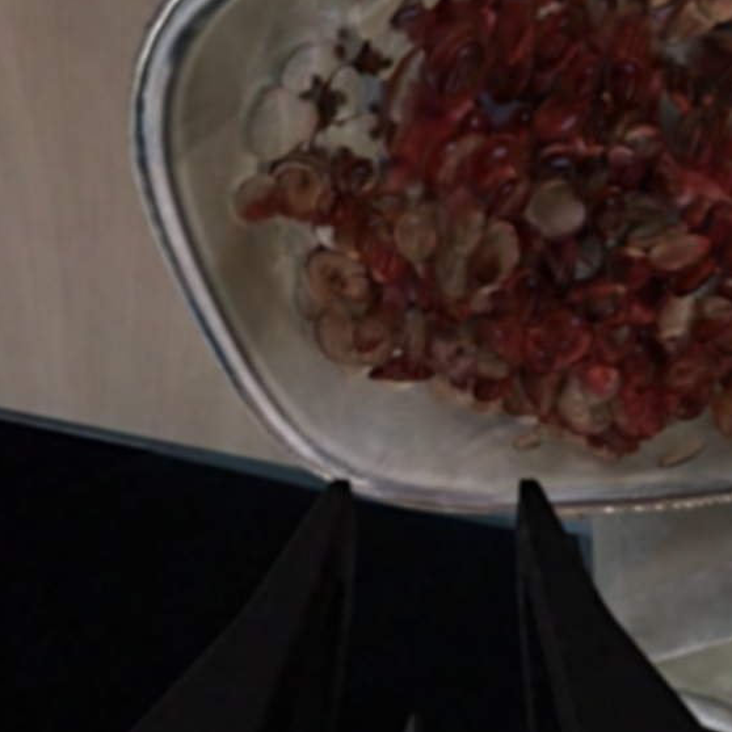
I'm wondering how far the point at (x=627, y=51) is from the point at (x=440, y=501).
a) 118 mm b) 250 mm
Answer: a
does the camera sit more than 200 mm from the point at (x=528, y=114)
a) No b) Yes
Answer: a
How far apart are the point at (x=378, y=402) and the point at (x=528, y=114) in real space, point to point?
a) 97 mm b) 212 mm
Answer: a
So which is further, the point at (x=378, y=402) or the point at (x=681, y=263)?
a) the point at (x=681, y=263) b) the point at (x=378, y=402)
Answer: b
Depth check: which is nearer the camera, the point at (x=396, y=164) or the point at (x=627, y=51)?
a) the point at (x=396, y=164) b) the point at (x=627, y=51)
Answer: b
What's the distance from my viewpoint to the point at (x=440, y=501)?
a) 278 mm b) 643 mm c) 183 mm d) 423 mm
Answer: c
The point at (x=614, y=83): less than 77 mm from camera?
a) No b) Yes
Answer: a
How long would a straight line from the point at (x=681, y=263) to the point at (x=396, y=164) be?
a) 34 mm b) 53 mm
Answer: b
